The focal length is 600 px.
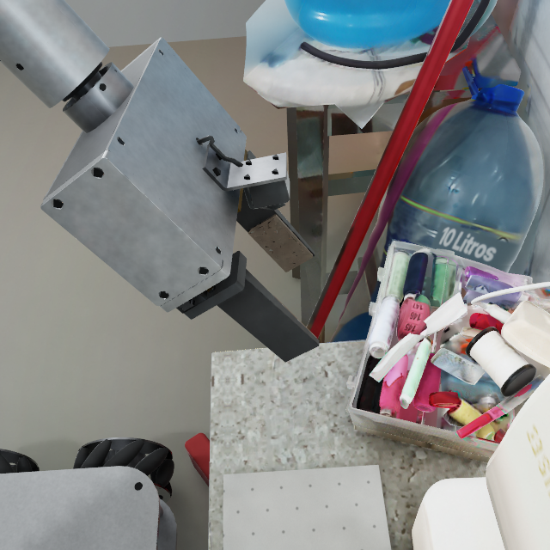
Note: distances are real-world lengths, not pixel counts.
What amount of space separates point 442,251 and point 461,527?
24.0 cm

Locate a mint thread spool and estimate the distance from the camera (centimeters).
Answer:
[405,401], 44.6 centimeters

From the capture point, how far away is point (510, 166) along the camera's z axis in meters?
0.703

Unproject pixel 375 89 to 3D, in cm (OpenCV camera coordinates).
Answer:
(11.7, -21.4, 70.0)

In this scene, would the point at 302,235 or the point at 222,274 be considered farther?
the point at 302,235

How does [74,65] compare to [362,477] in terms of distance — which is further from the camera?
[362,477]

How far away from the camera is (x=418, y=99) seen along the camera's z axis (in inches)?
26.77

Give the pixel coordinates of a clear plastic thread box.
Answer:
(368, 421)

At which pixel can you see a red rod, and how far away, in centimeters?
[382,170], 73.0 centimeters

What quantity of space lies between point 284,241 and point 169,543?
761mm

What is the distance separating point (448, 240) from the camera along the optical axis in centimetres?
72.8

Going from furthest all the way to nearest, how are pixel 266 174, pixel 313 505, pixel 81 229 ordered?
pixel 313 505, pixel 266 174, pixel 81 229

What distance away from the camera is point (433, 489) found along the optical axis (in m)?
0.380

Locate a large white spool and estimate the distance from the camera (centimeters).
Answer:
(496,349), 43.9 centimeters

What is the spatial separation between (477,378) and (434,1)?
0.444 metres

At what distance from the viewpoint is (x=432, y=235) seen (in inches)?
29.01

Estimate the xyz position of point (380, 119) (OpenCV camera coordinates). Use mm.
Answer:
(140, -207, 805)

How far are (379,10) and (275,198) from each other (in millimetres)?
440

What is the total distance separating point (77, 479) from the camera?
931mm

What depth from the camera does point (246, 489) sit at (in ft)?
1.507

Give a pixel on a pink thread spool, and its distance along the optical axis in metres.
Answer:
(390,391), 0.451 metres

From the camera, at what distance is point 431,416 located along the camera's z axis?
47.5cm
